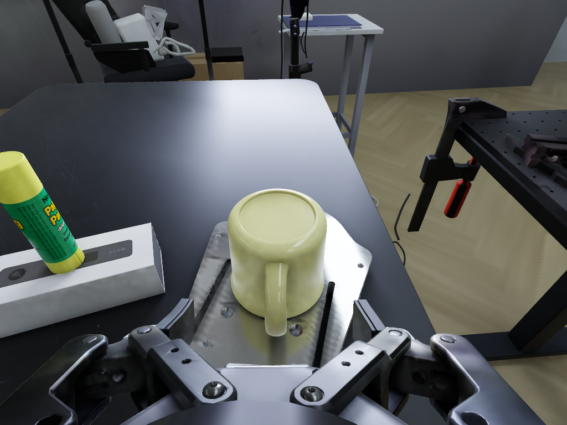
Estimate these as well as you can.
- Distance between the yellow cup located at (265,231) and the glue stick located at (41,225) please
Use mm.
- roughly 185 mm
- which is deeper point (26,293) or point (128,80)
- point (128,80)
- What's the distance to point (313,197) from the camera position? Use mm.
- roughly 461 mm
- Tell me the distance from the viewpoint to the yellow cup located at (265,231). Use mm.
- roughly 257 mm
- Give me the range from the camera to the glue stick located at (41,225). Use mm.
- roughly 262 mm
